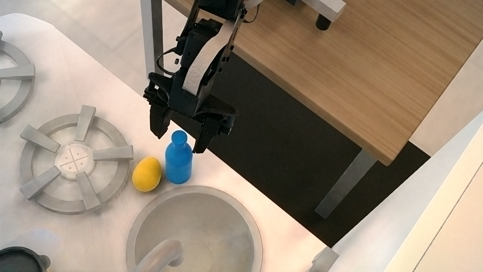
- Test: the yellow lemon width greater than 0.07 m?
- no
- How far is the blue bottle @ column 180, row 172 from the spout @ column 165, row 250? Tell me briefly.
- ~0.167 m
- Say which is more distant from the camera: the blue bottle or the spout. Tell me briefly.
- the blue bottle
